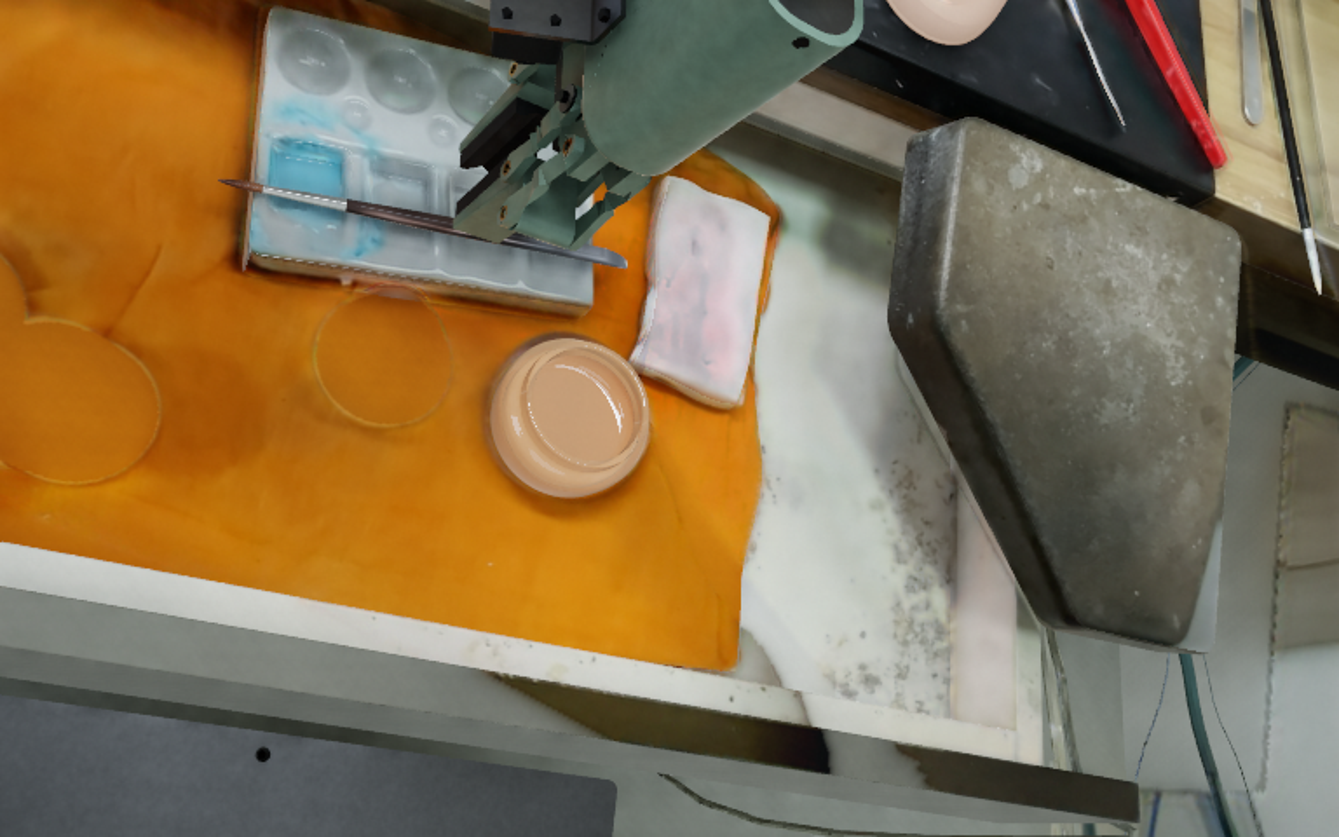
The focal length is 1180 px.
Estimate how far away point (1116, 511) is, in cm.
55.4
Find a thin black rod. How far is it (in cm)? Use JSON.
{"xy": [1264, 6], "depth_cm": 65.4}
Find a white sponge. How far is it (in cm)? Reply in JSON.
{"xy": [700, 224], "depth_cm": 64.6}
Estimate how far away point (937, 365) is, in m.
0.54
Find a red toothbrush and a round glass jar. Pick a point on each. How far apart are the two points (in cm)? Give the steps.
Red toothbrush: at (1165, 51), depth ≈ 58.8 cm
Round glass jar: at (591, 414), depth ≈ 58.4 cm
Difference in the image plane ≈ 33.7 cm
Depth difference = 58.8 − 58.4 = 0.4 cm
Distance = √(difference in the image plane² + depth difference²) = √(33.7² + 0.4²) = 33.7 cm
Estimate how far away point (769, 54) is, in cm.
34.4
